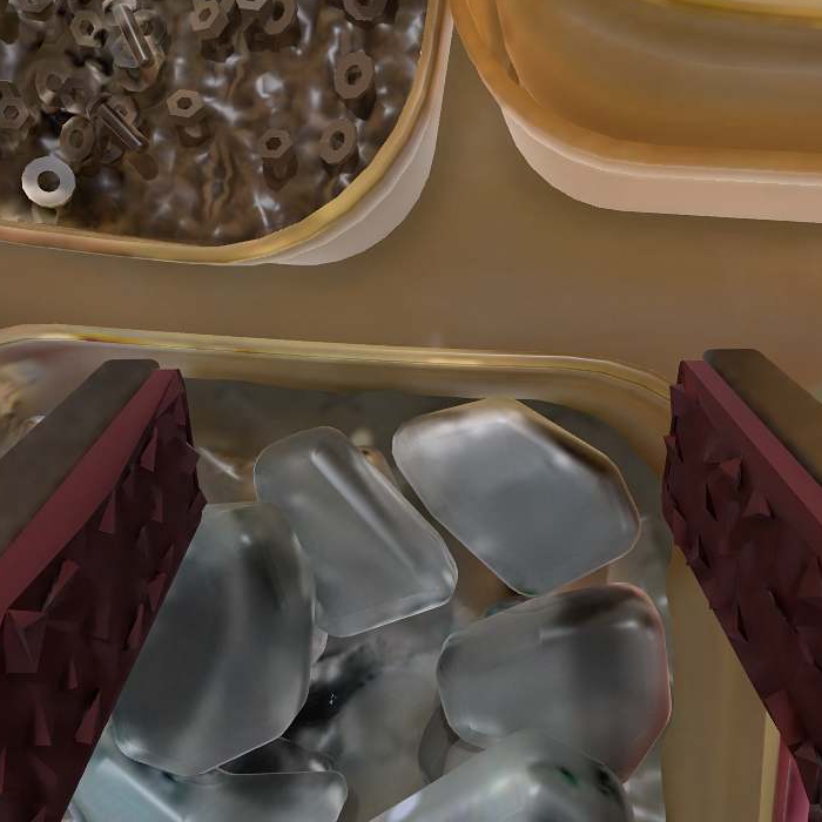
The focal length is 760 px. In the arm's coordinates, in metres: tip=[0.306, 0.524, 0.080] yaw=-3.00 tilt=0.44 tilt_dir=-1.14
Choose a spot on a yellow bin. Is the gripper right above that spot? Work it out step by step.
Yellow bin: pixel (412, 132)
Spot straight below the gripper: (471, 416)
Offset right in the picture ≈ -0.008 m
Offset up in the picture ≈ 0.046 m
Picture right, in the arm's axes = (cos(yaw), sin(yaw)) = (cos(-3.00), sin(-3.00)) = (-0.990, -0.141)
Picture up, in the arm's axes = (-sin(yaw), cos(yaw)) = (0.141, -0.990)
Move = offset right · picture right + offset up · picture up = -0.008 · (-0.990, -0.141) + 0.046 · (0.141, -0.990) = (0.014, -0.044) m
Target = tip + move = (0.306, 0.524) + (0.014, -0.044) = (0.320, 0.480) m
Distance to move = √(0.014² + (-0.044)²) = 0.046 m
Lined up (within 0.02 m)? 0.046 ≥ 0.02, so no
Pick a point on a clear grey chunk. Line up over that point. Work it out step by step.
Clear grey chunk: pixel (471, 478)
Spot straight below the gripper: (471, 416)
Offset right in the picture ≈ 0.001 m
Offset up in the picture ≈ -0.010 m
Picture right, in the arm's axes = (cos(yaw), sin(yaw)) = (cos(-3.00), sin(-3.00)) = (-0.990, -0.141)
Picture up, in the arm's axes = (-sin(yaw), cos(yaw)) = (0.141, -0.990)
Move = offset right · picture right + offset up · picture up = 0.001 · (-0.990, -0.141) + (-0.010) · (0.141, -0.990) = (-0.002, 0.010) m
Target = tip + move = (0.306, 0.524) + (-0.002, 0.010) = (0.304, 0.534) m
Distance to move = √((-0.002)² + 0.010²) = 0.010 m
Lined up before moving (within 0.02 m)? 0.010 < 0.02, so yes
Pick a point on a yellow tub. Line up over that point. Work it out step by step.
Yellow tub: pixel (641, 166)
Spot straight below the gripper: (471, 416)
Offset right in the picture ≈ 0.029 m
Offset up in the picture ≈ 0.040 m
Picture right, in the arm's axes = (cos(yaw), sin(yaw)) = (cos(-3.00), sin(-3.00)) = (-0.990, -0.141)
Picture up, in the arm's axes = (-sin(yaw), cos(yaw)) = (0.141, -0.990)
Move = offset right · picture right + offset up · picture up = 0.029 · (-0.990, -0.141) + 0.040 · (0.141, -0.990) = (-0.023, -0.044) m
Target = tip + move = (0.306, 0.524) + (-0.023, -0.044) = (0.283, 0.480) m
Distance to move = √((-0.023)² + (-0.044)²) = 0.050 m
Lined up before moving (within 0.02 m)? 0.050 ≥ 0.02, so no
